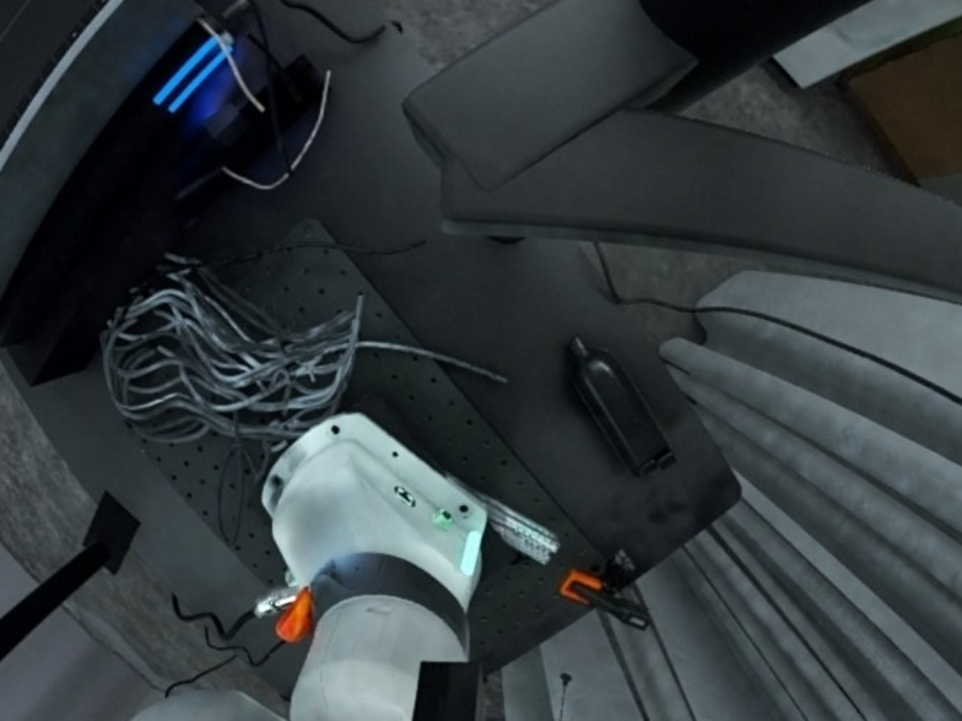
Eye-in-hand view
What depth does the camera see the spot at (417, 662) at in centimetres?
28.4
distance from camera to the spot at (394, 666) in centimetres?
27.1
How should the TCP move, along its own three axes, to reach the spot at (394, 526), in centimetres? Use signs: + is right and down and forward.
-7.8, 12.4, 26.2
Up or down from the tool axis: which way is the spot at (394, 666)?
down
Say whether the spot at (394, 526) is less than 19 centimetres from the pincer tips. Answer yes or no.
No.
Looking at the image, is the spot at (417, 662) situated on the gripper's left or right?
left
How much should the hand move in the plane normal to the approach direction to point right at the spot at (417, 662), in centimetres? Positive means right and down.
-4.5, 15.0
